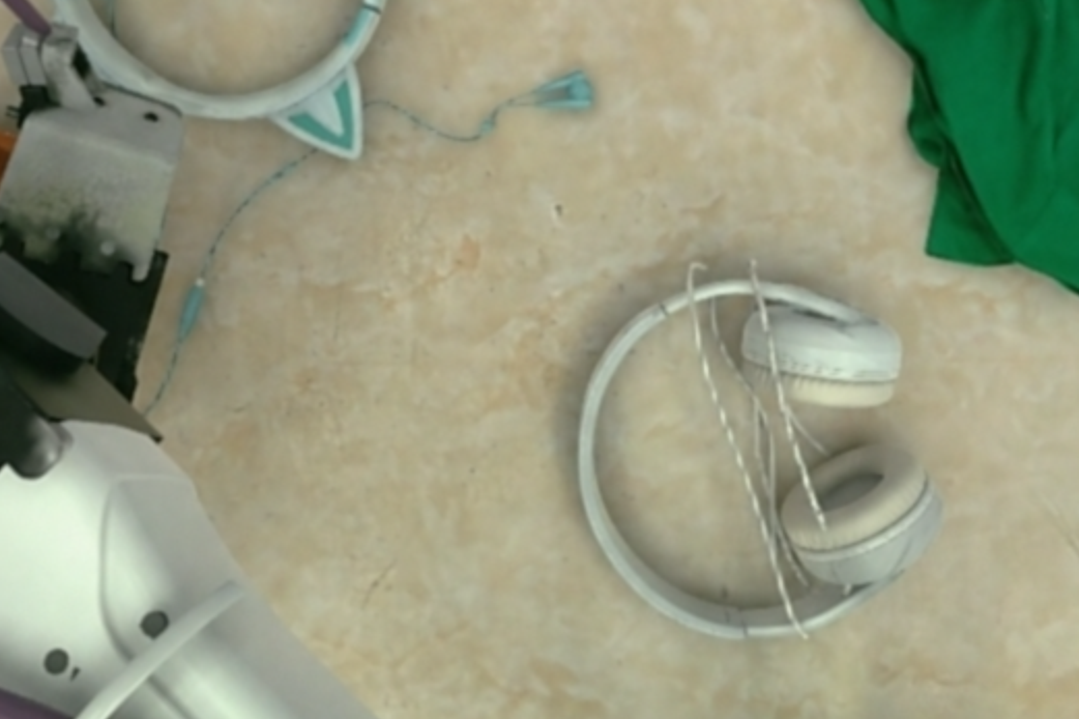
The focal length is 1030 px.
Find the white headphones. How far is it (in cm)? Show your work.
Location: (866, 490)
Edges: (609, 345), (854, 608)
Size in the image = √((854 − 609)² + (608 − 345)²) = 359 px
Real size ≈ 19.1 cm
Depth = focal length × real size ÷ size in the image = 1030 × 19.1 ÷ 359 = 54.8 cm
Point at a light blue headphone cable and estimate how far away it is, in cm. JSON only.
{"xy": [578, 100], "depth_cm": 58.4}
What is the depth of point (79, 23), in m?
0.534
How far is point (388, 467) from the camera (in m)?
0.576
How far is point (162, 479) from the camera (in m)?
0.240
